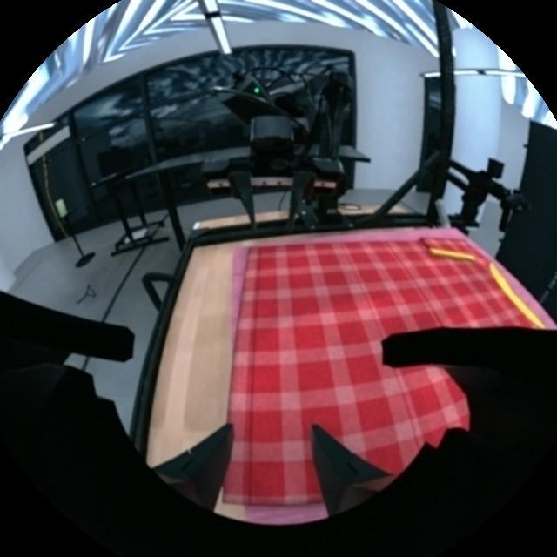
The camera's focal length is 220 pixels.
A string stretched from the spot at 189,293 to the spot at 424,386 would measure 41 centimeters.
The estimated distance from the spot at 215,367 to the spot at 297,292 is 16 centimeters.
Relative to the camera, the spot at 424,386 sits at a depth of 14 centimeters.
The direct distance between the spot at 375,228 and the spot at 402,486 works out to 65 centimeters.
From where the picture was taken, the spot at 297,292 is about 24 centimeters away.
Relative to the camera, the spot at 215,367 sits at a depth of 28 centimeters.
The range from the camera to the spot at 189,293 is 41 centimeters.
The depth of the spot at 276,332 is 20 centimeters.
